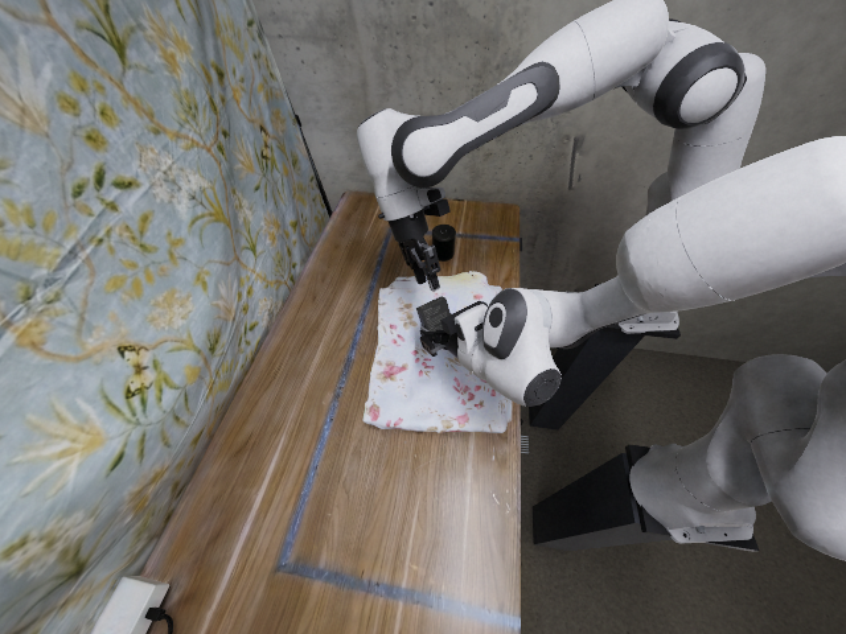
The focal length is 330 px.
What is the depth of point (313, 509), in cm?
71.4
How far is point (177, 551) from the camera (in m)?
0.68
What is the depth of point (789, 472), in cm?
40.0
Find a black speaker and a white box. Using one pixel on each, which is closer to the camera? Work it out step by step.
Black speaker: at (439, 233), depth ~ 109.1 cm
White box: at (124, 606), depth ~ 58.9 cm
Depths: 58.9 < 109.1
Closer to the camera: white box
